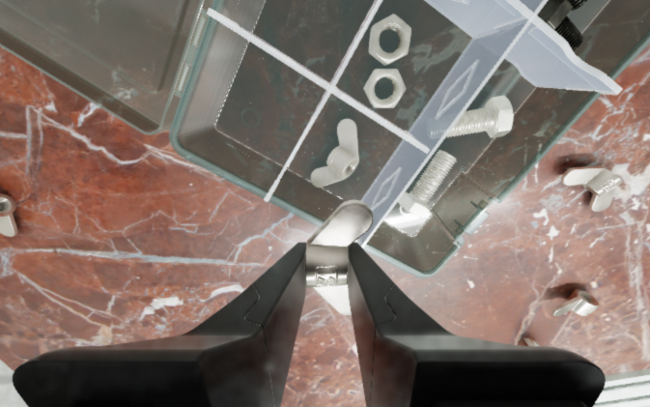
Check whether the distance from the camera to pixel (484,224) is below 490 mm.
yep
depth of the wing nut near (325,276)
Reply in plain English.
I'd say 100 mm.
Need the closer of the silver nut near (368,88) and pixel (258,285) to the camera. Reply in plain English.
I'd say pixel (258,285).
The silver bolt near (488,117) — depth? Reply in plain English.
Approximately 162 mm.
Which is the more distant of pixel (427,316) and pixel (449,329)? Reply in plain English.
That's pixel (449,329).
